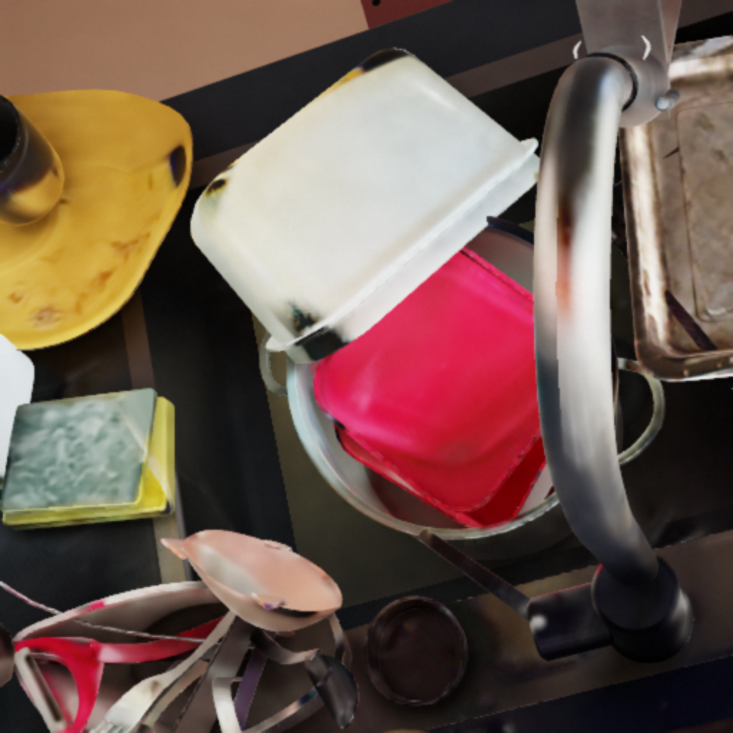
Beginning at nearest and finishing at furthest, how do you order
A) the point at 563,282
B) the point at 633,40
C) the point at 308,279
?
1. the point at 563,282
2. the point at 633,40
3. the point at 308,279

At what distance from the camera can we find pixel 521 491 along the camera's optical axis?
95.5 centimetres

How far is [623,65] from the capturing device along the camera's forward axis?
0.538 m

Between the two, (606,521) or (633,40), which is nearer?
(606,521)

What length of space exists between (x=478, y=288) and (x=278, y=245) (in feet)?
0.452

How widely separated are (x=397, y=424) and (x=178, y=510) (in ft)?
0.536

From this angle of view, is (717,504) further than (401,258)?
Yes

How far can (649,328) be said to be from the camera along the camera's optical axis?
2.609 ft

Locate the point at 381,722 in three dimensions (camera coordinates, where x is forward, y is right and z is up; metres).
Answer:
(0.802, 0.009, -0.221)

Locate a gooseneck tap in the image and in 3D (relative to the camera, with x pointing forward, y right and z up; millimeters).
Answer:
(576, 188), at (444, 72, 61)

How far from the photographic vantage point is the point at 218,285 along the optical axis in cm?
106.4

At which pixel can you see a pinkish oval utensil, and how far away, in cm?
[295,587], 71.8 cm

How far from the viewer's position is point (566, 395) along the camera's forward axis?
0.446 meters

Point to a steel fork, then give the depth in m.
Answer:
(132, 702), 0.723 m

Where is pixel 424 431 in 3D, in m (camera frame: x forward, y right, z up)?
(0.857, 0.038, -0.043)

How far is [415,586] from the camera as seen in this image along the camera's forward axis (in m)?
0.962

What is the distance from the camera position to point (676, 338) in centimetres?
80.1

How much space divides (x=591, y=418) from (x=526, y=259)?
0.445 m

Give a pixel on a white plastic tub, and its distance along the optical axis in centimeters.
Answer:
(434,159), 85.7 centimeters

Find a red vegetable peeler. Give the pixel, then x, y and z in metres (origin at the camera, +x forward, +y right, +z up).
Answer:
(76,654), at (0.774, -0.174, -0.173)

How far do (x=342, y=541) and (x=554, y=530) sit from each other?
17.5 centimetres

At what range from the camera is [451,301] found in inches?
34.00
